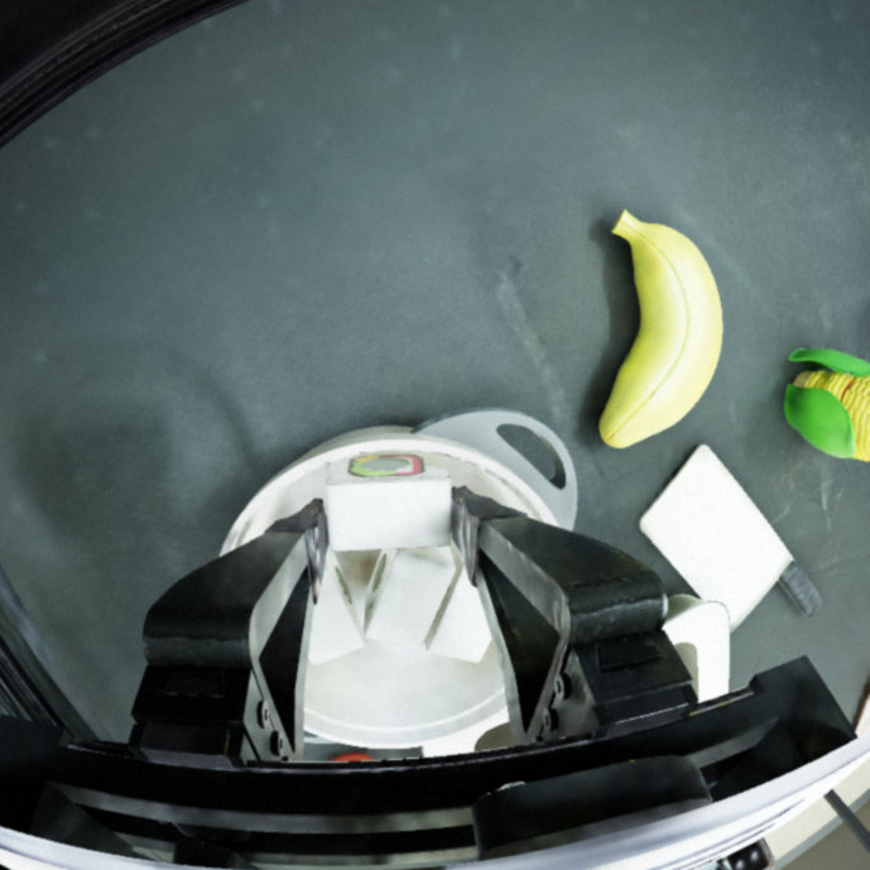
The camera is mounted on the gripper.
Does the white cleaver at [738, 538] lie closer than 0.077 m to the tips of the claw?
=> no
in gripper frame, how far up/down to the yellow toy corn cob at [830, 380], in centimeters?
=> For the arm to point straight at the yellow toy corn cob at [830, 380], its up/down shift in the tool frame is 3.9 cm up.
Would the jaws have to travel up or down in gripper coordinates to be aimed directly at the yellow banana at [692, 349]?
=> Shift up.
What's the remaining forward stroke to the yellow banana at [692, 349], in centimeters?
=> 2.3 cm ahead.
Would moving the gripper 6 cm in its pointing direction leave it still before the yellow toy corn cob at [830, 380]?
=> no
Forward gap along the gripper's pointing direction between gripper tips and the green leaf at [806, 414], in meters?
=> 0.024 m forward.
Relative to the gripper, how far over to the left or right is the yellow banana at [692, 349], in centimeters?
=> It comes to 11.3 cm to the right.
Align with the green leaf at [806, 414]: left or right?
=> Pretty sure it's right.
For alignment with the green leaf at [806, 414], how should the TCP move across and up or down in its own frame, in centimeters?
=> Go 19.8 cm to the right and 2.0 cm up.
